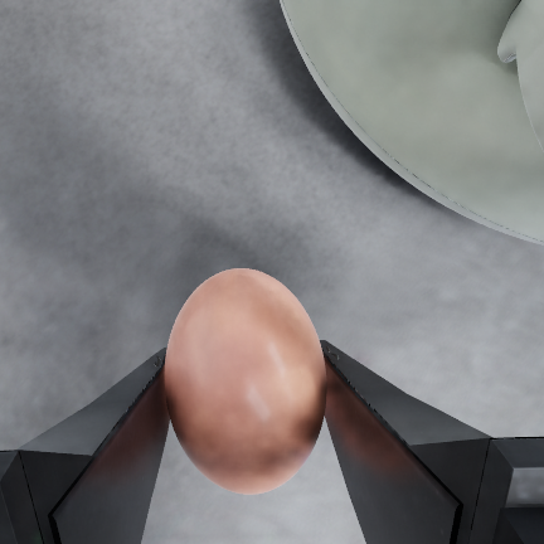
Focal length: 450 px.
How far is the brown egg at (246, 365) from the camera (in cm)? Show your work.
True span ≈ 5.4 cm
Endpoints: (246, 268), (246, 494)
Span in the image = 494 - 268 = 226 px
Distance = focal length · true span / span in the image = 450 · 5.4 / 226 = 10.8 cm
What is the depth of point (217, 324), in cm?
10.3
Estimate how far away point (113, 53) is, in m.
0.18
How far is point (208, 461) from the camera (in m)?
0.10
